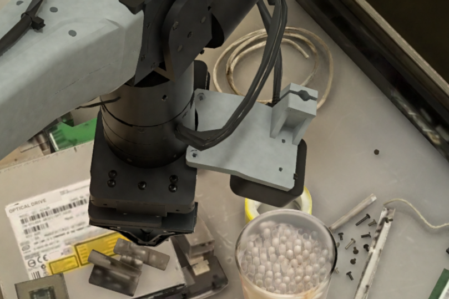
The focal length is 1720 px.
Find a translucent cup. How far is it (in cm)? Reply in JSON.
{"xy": [288, 245], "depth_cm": 117.7}
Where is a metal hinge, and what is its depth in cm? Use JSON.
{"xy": [131, 263], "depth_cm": 122.5}
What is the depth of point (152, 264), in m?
1.230
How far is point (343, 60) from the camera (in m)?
1.346
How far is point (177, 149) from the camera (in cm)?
105.1
